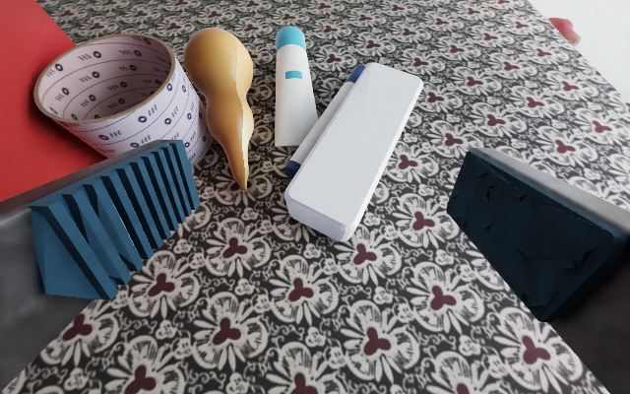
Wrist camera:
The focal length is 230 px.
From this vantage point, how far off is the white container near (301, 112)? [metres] 0.184 m
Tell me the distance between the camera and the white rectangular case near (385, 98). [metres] 0.166 m
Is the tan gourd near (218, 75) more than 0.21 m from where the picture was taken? no
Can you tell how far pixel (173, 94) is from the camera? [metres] 0.135 m
